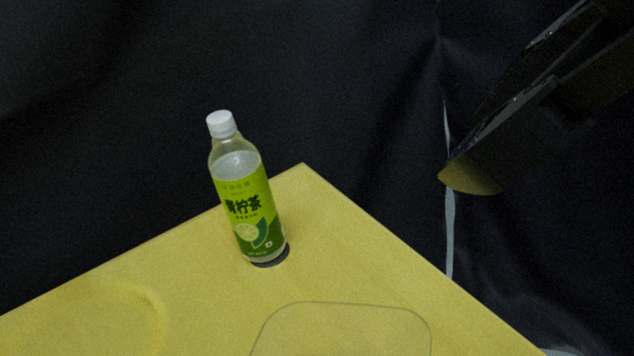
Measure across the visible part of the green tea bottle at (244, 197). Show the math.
Real size ≈ 6.3 cm
Edges: (222, 205), (270, 189)
Size in pixels = √((270 − 222)² + (205 − 189)²) = 51 px
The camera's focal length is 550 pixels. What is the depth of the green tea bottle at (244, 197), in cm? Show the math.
Distance from the camera = focal length × real size / size in pixels = 550 × 6.3 / 51 = 67.9 cm
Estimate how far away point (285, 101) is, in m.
1.088
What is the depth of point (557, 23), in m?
0.292
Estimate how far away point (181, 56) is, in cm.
92.5
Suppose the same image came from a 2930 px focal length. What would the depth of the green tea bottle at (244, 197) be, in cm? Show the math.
Distance from the camera = focal length × real size / size in pixels = 2930 × 6.3 / 51 = 361.9 cm
